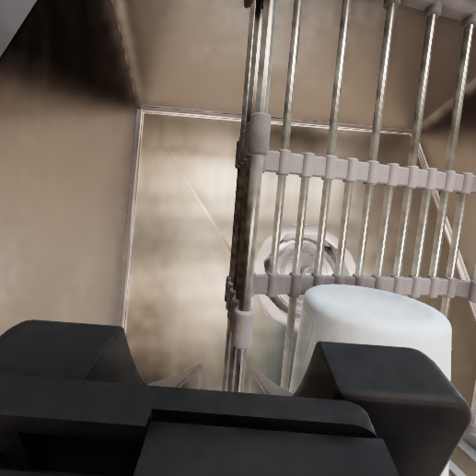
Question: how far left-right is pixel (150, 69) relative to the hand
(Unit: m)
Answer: That's 0.083 metres to the left.

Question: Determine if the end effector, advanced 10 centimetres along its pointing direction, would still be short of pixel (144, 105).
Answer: Yes.

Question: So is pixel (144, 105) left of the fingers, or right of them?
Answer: Easy: left.

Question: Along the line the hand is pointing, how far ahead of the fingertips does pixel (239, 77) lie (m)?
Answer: 0.189 metres ahead.

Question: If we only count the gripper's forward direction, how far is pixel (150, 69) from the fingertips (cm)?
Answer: 17.3 centimetres forward.

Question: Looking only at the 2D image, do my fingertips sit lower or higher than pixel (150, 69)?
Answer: In the 2D image, the fingertips appear lower than pixel (150, 69).

